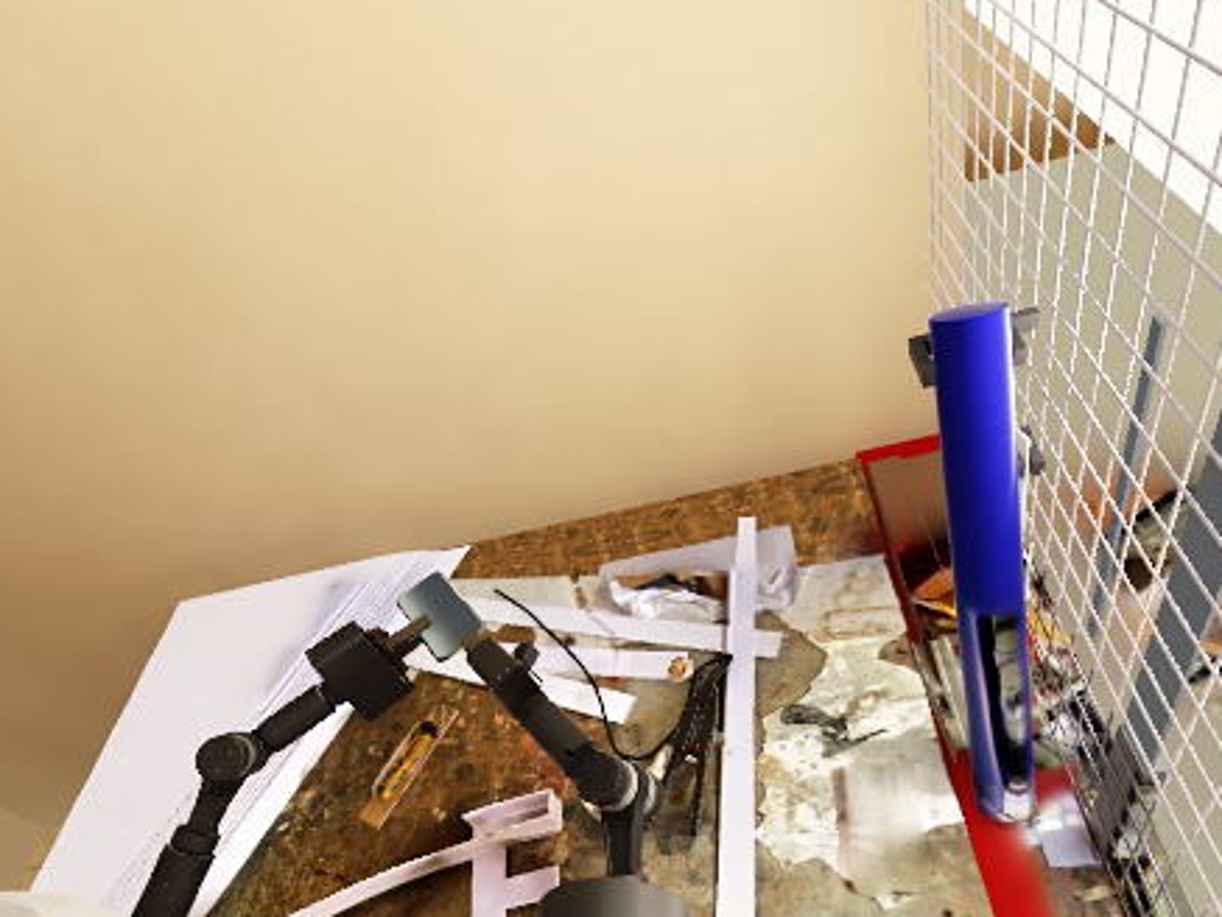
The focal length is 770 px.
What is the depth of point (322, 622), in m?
1.487
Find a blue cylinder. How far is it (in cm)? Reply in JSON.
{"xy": [991, 636], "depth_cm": 84.5}
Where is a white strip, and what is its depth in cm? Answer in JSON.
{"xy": [669, 636], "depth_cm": 124.4}
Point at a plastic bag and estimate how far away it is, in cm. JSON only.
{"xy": [683, 580], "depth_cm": 130.0}
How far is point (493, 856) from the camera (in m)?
1.083
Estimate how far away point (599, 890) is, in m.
0.419
